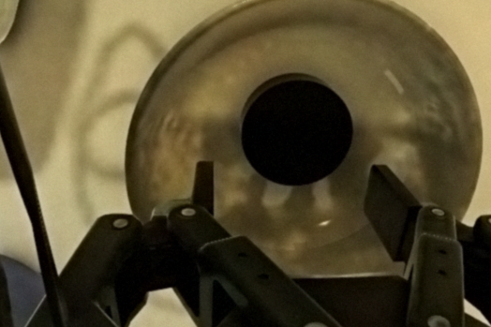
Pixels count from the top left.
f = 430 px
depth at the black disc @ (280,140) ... 18.2 cm
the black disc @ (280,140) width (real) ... 4.9 cm
